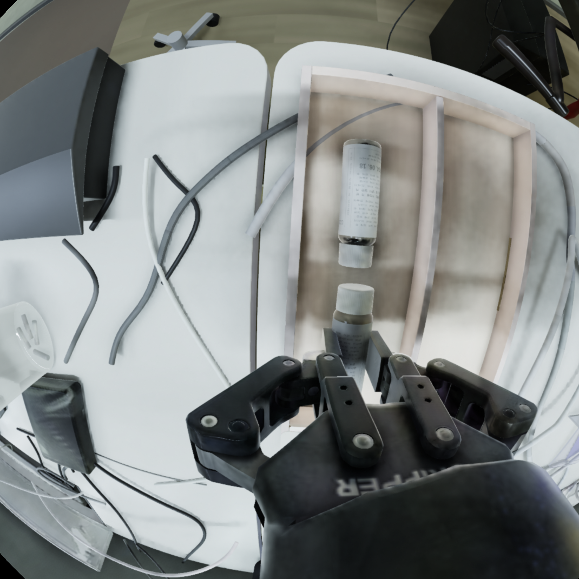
1. Depth to the clear divider panel at pixel (x=570, y=449), please.
approx. 8.1 inches
2. Report the point-to-point distance between the small bottle at pixel (x=354, y=176) and the point at (x=281, y=35).
approx. 41.1 inches
3. Depth ordering question: the point at (x=281, y=35) in front of the black power adapter at pixel (x=67, y=428) relative to the camera? Yes or no?
no
4. Need the closer of the light grey cable at pixel (x=553, y=375) and the small bottle at pixel (x=354, y=176) to the camera.
the small bottle
